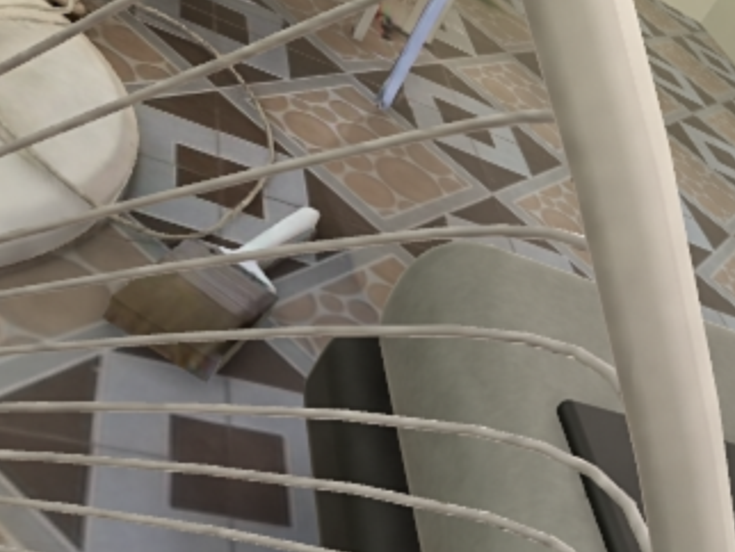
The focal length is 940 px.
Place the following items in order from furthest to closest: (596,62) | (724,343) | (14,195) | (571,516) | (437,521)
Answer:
(14,195), (724,343), (437,521), (571,516), (596,62)

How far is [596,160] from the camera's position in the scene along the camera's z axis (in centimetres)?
3.2

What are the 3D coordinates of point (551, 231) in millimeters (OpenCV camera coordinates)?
(15, -4, 74)

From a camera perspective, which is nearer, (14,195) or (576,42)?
(576,42)

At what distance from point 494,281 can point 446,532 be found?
132mm

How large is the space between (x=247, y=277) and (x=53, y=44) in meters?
0.573

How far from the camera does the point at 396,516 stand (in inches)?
16.72

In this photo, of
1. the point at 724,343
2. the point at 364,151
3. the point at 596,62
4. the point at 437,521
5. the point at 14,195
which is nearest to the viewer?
the point at 596,62

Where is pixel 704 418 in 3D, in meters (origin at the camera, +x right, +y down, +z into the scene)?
(0.013, 0.005, 0.034)

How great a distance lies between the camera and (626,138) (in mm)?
32

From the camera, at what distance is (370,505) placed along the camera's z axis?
432 millimetres

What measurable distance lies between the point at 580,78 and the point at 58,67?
74.2cm

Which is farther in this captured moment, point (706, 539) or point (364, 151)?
point (364, 151)

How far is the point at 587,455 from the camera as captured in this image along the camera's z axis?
362 millimetres

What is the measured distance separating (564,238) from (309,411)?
43mm

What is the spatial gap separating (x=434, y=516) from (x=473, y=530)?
29mm

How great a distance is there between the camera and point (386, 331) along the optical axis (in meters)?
0.094

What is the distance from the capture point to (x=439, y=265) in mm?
462

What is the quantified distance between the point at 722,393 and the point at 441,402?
16.5 cm

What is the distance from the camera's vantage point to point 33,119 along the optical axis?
66.0 cm

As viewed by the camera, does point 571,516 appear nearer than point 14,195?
Yes

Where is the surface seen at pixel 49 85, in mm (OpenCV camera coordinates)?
(-215, -129, 698)

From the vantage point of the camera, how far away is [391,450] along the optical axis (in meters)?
0.455
